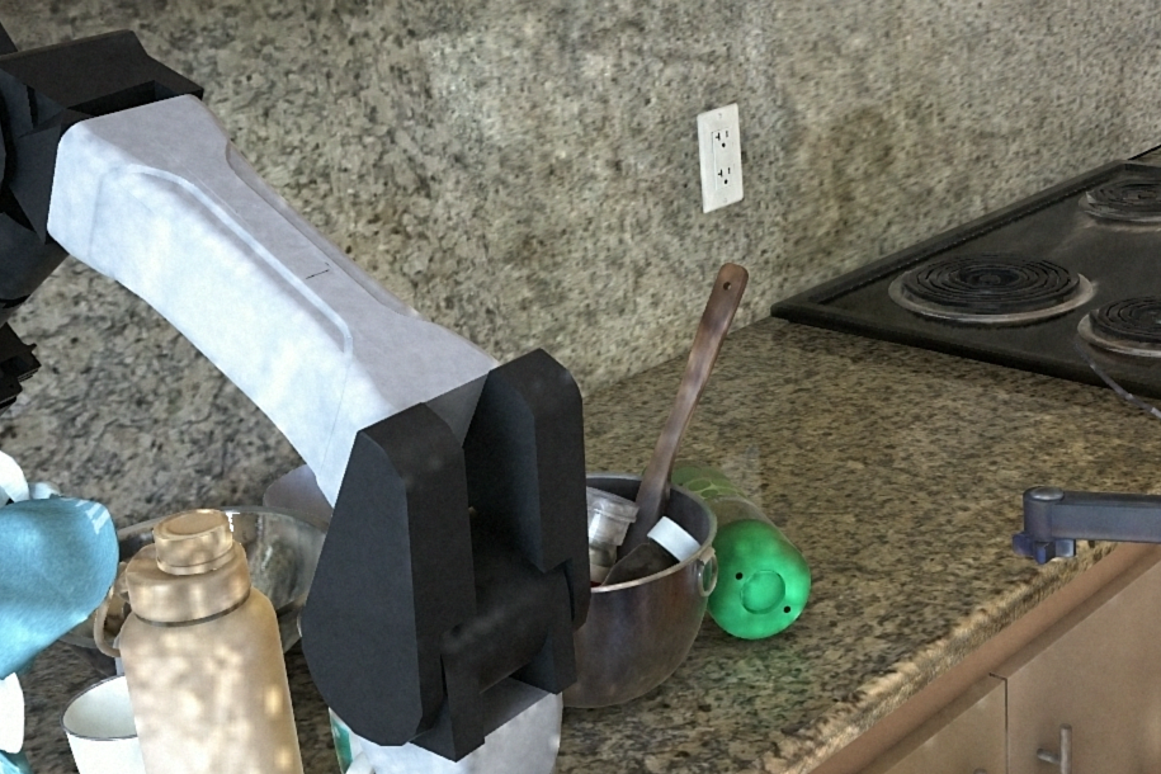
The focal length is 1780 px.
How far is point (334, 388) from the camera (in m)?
0.61
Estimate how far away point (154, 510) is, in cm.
153.3
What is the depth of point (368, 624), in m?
0.61
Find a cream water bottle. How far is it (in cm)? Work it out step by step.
Location: (237, 720)
Endpoints: (135, 724), (290, 697)
Span in pixels = √((290 − 135)² + (724 − 697)²) = 157 px
Physical span ≈ 9.0 cm
Depth = focal length × physical span / span in pixels = 1780 × 9.0 / 157 = 102.0 cm
